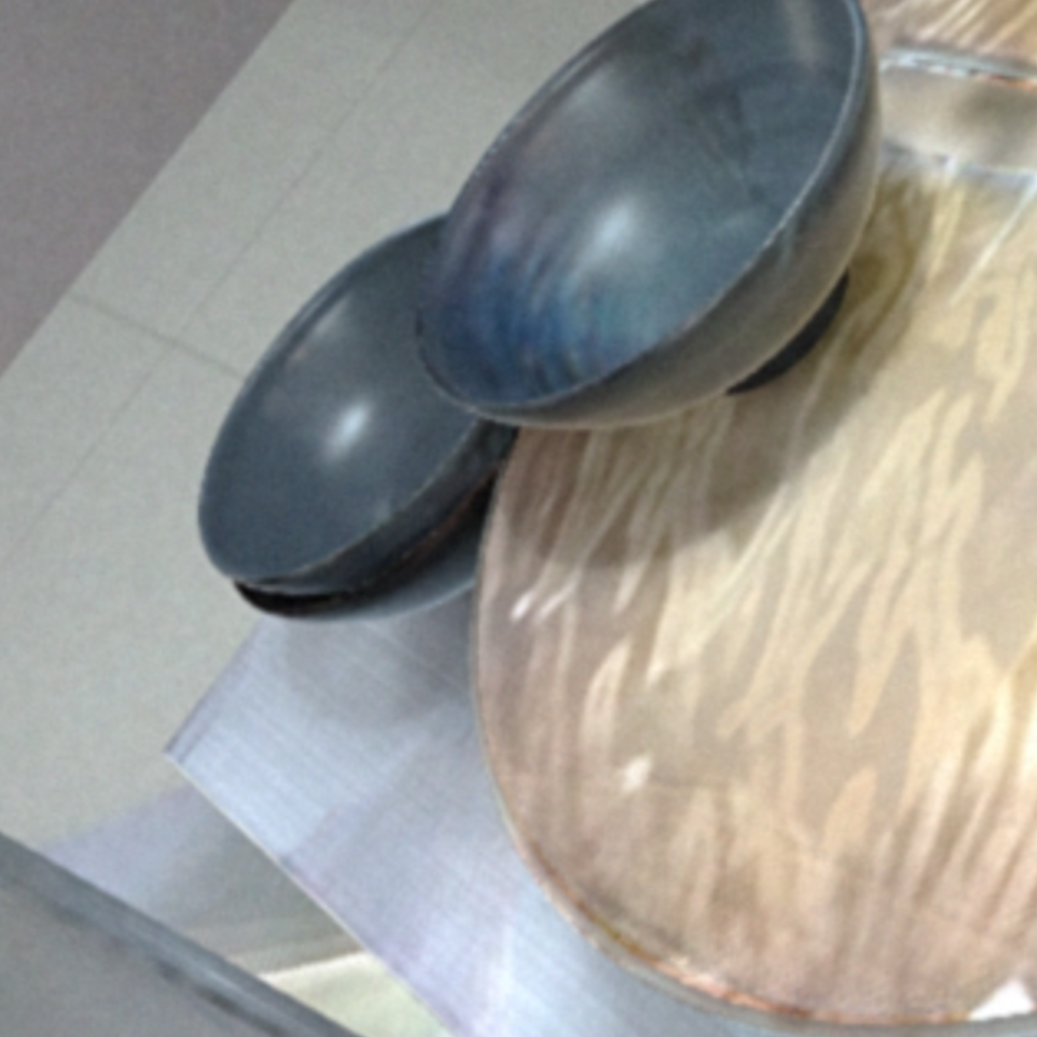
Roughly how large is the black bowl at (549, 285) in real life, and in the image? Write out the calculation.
Actual size ≈ 16.3 cm
Opposite edges: (479, 415), (868, 26)
Apparent size = √((868 − 479)² + (415 − 26)²) = 550 px
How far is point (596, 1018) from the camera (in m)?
0.709
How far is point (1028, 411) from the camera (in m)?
0.620
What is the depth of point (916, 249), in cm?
69.9
